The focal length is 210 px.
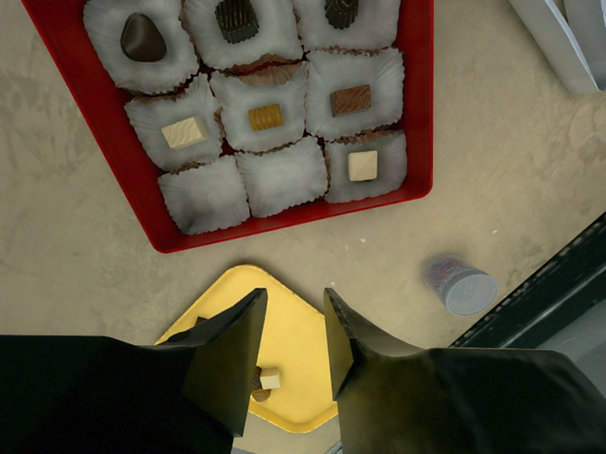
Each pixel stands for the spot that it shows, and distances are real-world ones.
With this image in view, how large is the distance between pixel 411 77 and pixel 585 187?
10.38 inches

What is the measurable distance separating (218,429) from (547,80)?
369 millimetres

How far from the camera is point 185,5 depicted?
0.164 m

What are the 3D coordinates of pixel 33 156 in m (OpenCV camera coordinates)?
(-0.273, -0.072, 0.217)

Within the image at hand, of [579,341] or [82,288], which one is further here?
[579,341]

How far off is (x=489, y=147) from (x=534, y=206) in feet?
0.334

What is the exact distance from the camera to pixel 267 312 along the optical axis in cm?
29.3

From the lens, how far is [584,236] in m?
0.269

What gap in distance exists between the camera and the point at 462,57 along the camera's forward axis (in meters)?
0.200

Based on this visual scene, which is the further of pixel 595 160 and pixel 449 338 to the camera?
pixel 449 338

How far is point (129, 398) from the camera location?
0.120 feet

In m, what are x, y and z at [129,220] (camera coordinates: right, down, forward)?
(-0.198, -0.008, 0.244)

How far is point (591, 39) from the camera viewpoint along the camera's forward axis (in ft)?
0.607

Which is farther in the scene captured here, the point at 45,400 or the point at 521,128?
the point at 521,128

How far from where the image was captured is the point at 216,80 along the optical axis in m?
0.188

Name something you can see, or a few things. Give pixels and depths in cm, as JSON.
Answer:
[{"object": "white paper cup", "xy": [321, 84], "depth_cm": 20.0}, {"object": "red box", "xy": [68, 54], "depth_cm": 14.9}]

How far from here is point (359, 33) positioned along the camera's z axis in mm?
188

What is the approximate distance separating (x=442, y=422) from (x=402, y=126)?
0.755 feet
